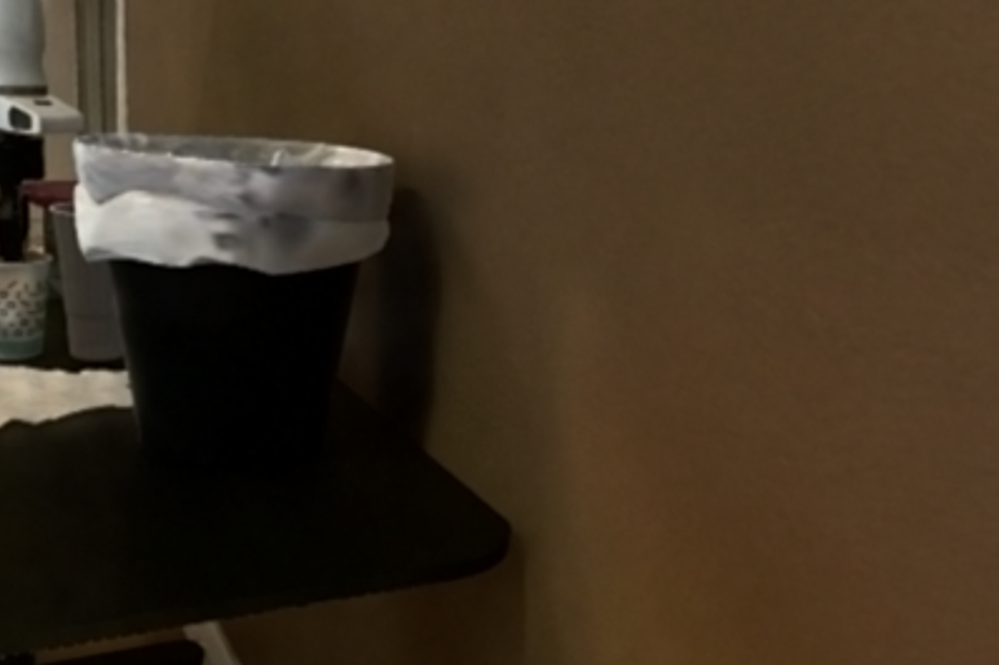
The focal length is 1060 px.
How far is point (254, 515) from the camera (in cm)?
86.2
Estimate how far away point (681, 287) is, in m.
0.671
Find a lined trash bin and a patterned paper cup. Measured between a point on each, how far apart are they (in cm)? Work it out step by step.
Lined trash bin: pixel (131, 199), depth ~ 83.1 cm
Patterned paper cup: pixel (18, 337), depth ~ 121.0 cm
Offset in the image plane ~ 27.6 cm
Depth offset = 121.0 - 83.1 = 37.9 cm
Total distance = sqrt(offset in the image plane**2 + depth offset**2) = sqrt(27.6**2 + 37.9**2) = 46.9 cm
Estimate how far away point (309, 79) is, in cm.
127.7
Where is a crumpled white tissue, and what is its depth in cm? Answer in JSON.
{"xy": [31, 402], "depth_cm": 106.6}
